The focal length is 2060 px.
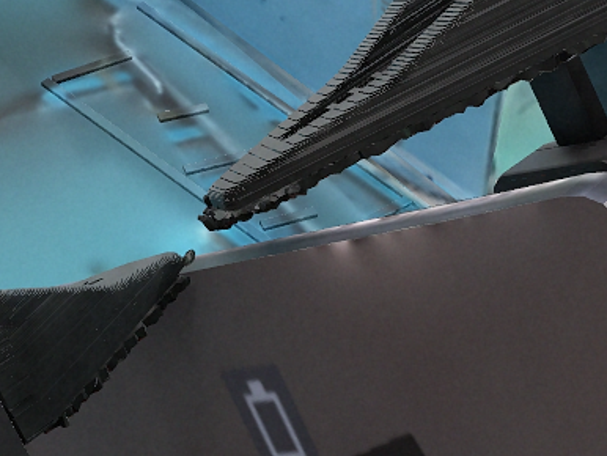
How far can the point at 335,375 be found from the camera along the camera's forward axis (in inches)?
12.76

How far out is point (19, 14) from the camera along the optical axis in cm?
65.2

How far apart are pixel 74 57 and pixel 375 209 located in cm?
10.8

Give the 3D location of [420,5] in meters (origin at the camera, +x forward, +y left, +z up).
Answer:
(0.346, -0.020, 0.037)

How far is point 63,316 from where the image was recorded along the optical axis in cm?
29.2

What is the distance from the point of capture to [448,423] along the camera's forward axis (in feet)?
1.022

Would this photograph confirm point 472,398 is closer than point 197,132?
Yes

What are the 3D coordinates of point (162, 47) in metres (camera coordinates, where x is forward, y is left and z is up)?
(0.648, 0.044, 0.056)

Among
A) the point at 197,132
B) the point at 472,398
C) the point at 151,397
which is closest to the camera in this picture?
the point at 472,398

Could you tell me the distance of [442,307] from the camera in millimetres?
300

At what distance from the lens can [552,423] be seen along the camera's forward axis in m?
0.296

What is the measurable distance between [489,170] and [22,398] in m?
0.337

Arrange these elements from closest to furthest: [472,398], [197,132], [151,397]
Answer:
[472,398]
[151,397]
[197,132]

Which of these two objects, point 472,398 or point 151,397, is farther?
point 151,397

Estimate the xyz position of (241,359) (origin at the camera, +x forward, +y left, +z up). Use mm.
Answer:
(338, 10, -22)

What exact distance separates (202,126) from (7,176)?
6.1 cm

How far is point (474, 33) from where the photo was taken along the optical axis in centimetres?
30.8

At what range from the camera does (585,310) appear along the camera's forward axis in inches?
11.07

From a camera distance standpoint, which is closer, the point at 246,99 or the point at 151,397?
the point at 151,397

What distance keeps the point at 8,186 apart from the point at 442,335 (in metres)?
0.321

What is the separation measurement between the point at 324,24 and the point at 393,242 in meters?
0.323

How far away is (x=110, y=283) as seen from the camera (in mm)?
315

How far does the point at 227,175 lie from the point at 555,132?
108 mm
